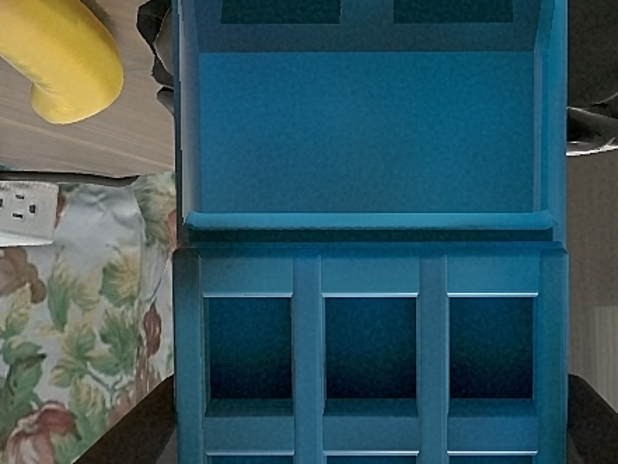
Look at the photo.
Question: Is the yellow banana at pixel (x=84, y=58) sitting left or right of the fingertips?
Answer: Left

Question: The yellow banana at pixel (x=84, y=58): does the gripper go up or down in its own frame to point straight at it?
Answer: Down

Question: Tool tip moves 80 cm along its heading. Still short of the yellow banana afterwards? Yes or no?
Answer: No

